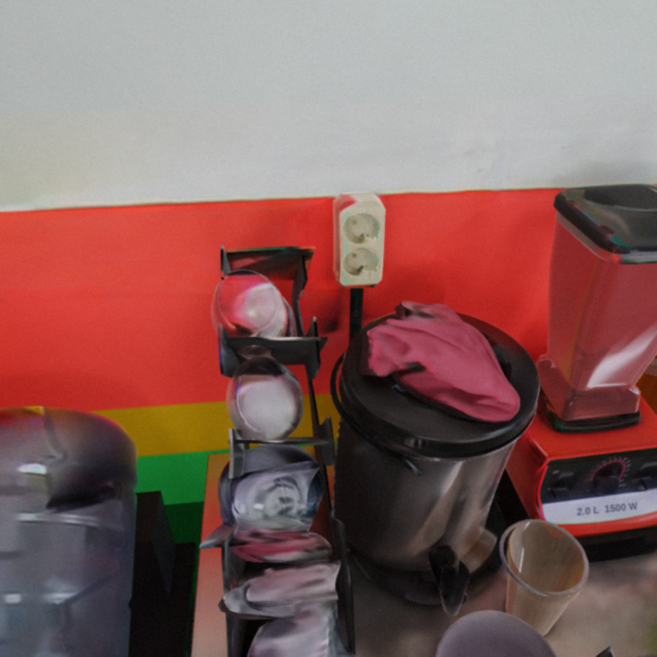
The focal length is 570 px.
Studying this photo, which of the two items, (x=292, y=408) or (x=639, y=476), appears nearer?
(x=292, y=408)

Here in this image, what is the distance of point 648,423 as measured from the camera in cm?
71.1

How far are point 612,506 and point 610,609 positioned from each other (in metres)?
0.119

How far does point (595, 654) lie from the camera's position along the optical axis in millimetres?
641

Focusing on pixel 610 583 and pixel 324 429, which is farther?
pixel 610 583

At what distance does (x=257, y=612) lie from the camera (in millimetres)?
477

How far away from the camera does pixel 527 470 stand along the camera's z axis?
0.698m

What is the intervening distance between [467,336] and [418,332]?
0.168ft

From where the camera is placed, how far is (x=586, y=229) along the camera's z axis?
1.898 ft

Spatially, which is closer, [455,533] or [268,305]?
[268,305]

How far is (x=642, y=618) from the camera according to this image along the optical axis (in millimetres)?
675

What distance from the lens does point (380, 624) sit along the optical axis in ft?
2.198

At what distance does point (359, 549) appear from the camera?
0.703 meters

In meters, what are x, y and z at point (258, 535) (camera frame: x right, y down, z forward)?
(-0.067, 0.199, 0.551)

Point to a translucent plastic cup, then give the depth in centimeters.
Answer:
(551, 564), 66.5 centimeters

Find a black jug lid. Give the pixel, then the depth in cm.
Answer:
[610,207], 57.8 cm

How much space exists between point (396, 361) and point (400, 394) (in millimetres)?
35

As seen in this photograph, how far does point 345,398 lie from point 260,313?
0.144 m

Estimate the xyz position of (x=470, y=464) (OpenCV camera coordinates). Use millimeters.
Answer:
(142, 136, 575)

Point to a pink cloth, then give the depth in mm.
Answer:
(411,348), 586 mm
